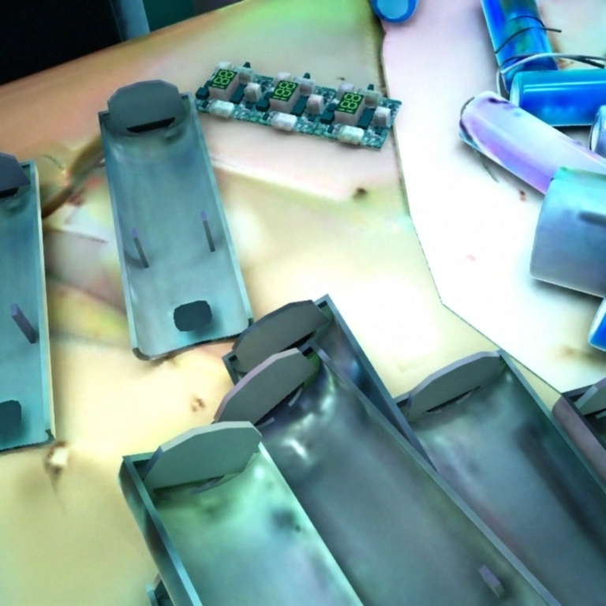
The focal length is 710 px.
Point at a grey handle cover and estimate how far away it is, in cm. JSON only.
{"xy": [166, 254], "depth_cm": 22.3}
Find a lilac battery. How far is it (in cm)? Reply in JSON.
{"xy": [499, 124], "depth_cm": 22.4}
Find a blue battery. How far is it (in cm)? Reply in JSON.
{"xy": [528, 87], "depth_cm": 23.2}
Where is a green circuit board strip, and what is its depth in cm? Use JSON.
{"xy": [294, 111], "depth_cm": 25.7}
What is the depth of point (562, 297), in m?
0.20
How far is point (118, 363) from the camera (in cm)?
20.4
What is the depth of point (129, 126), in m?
0.25
